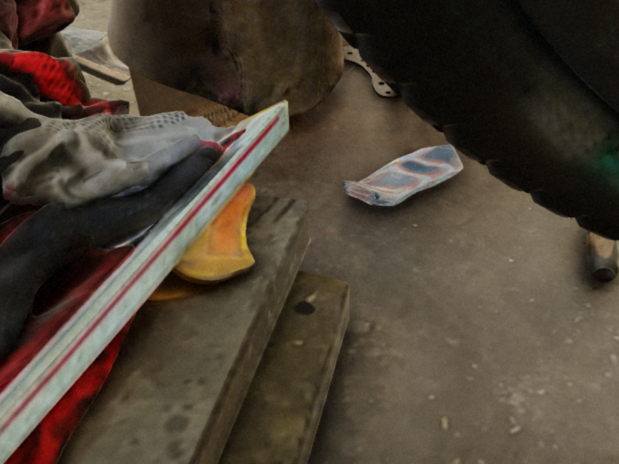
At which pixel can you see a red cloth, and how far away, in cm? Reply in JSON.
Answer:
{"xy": [58, 301], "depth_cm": 36.6}

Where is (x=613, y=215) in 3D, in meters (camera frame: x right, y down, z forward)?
(0.099, -0.005, 0.212)

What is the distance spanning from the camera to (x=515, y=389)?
17.26 inches

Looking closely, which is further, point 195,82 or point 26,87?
point 195,82

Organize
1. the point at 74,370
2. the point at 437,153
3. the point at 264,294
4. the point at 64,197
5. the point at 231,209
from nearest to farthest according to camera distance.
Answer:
the point at 74,370 < the point at 64,197 < the point at 264,294 < the point at 231,209 < the point at 437,153

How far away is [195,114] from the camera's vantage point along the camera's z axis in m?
0.843

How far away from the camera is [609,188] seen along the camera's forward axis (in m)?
0.201

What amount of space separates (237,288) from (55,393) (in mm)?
121

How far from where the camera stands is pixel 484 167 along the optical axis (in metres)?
0.628

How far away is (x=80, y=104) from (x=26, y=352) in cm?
16.2

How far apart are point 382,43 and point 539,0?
1.61 inches

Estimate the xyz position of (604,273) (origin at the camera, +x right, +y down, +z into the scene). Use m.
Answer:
(0.224, 0.031, 0.496)

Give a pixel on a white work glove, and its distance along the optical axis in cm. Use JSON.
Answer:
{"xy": [43, 181], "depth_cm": 36.1}

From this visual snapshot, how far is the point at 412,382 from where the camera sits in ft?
1.457

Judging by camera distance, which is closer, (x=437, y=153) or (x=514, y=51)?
(x=514, y=51)

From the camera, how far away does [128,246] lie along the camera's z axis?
1.236 ft

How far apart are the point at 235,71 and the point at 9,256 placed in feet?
1.064

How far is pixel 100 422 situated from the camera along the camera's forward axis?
33.9cm

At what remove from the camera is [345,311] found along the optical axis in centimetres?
45.8
